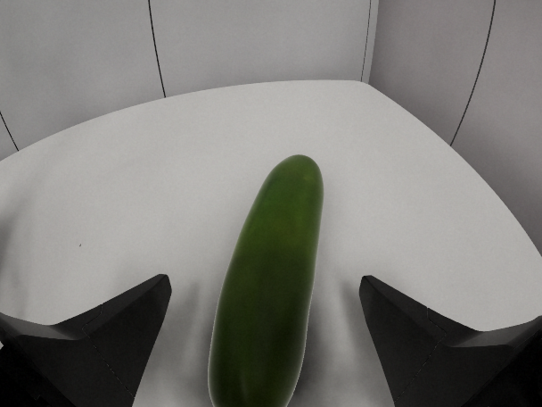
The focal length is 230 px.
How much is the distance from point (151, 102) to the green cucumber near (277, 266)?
Approx. 38.4 cm.

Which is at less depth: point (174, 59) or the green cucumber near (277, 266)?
The green cucumber near (277, 266).

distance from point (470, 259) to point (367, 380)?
Approx. 12.9 cm.

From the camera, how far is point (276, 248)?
Approx. 10.5 cm.

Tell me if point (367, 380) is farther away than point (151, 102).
No.

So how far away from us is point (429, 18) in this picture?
Approx. 21.3 cm.

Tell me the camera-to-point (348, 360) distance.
Approx. 10.2 cm.

